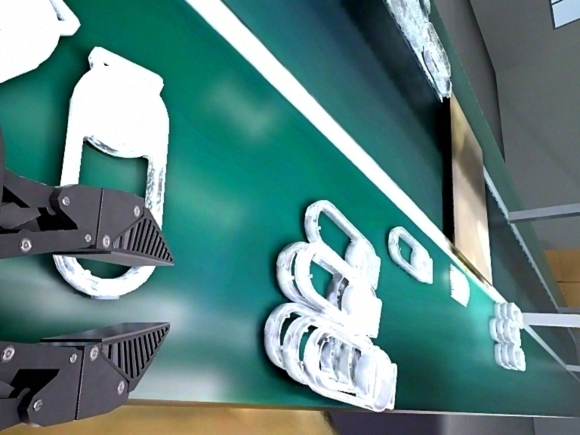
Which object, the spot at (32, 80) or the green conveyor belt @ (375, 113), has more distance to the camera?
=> the green conveyor belt @ (375, 113)
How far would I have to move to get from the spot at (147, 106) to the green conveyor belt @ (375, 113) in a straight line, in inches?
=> 17.5 inches
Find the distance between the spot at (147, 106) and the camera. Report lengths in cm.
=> 26.4 centimeters
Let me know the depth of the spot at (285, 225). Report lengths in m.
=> 0.370 meters
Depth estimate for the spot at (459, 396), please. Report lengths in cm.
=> 71.0 centimeters
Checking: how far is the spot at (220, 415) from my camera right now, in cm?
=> 29.6 centimeters
